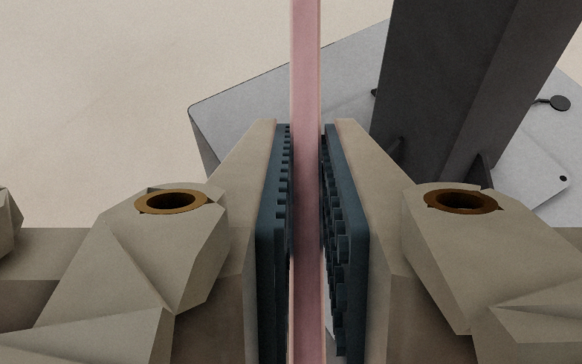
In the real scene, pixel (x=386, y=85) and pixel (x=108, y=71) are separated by 81.9 centimetres, point to point.
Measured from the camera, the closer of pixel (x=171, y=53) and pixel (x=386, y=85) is pixel (x=386, y=85).
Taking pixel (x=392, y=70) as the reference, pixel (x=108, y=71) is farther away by 63.0 centimetres.
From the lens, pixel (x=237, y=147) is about 7.9 centimetres away.
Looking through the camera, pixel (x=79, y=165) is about 99.5 centimetres away.
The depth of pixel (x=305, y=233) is 8.4 centimetres.
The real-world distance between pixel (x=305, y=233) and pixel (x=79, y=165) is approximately 100.9 centimetres.
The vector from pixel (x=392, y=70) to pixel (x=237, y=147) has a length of 45.6 centimetres.
